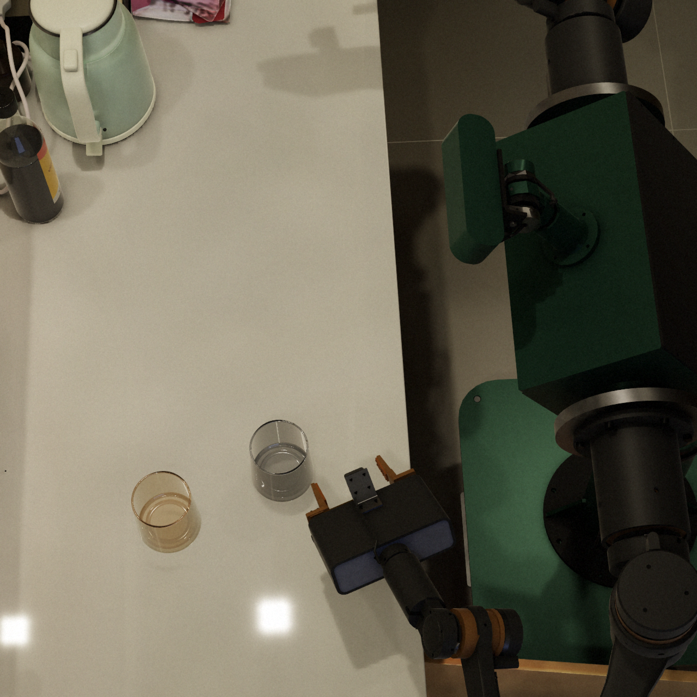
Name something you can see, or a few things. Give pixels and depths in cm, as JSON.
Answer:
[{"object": "mint green kettle", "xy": [102, 74], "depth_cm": 202.9}, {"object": "dark sauce bottle", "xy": [19, 158], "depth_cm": 195.9}, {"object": "white power cord", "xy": [5, 8], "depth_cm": 214.5}, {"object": "drinking glass", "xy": [178, 521], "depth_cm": 183.0}, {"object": "grey glass", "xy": [292, 465], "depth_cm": 194.2}]

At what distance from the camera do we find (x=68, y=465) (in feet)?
6.417

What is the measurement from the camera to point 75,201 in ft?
6.950

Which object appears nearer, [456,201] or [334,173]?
[456,201]

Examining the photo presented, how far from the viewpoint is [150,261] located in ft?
6.817

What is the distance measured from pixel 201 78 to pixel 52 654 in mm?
826

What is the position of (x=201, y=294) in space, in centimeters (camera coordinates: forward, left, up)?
(205.6, 19.2, 7.1)

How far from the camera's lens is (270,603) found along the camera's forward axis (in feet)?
6.161

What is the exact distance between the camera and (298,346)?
202.2 cm

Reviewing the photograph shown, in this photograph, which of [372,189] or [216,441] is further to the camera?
[372,189]

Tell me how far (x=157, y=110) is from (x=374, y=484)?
2.049 ft

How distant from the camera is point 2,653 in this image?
6.088 feet

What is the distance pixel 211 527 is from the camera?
1.919 m

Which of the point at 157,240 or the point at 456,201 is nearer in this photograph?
the point at 456,201

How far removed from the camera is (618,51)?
1886 millimetres

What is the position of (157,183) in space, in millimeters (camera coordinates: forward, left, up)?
(2128, 257, 222)

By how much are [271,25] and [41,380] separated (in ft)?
2.027

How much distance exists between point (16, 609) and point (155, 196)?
1.915 feet
